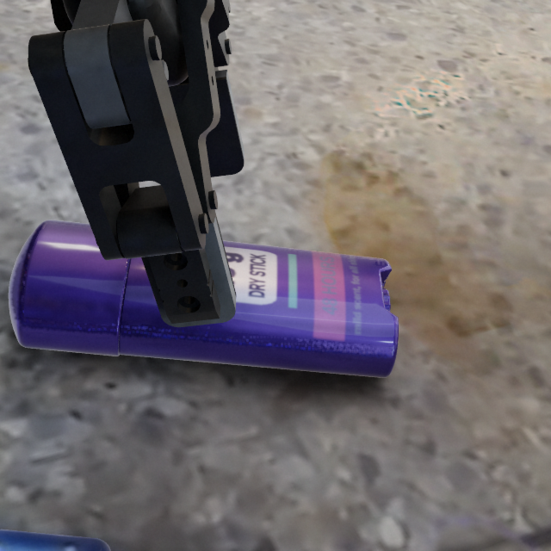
depth of the point at (272, 217)
Report lengths in m. Answer in a sentence.
It's about 0.385 meters away.
Can you estimate how far the point at (96, 256) is from the point at (485, 33) in m? Tell me briefly.
Somewhere around 0.330 meters.
Depth comparison between the point at (218, 300) and the point at (485, 33): which is farther? Tell me briefly.
The point at (485, 33).
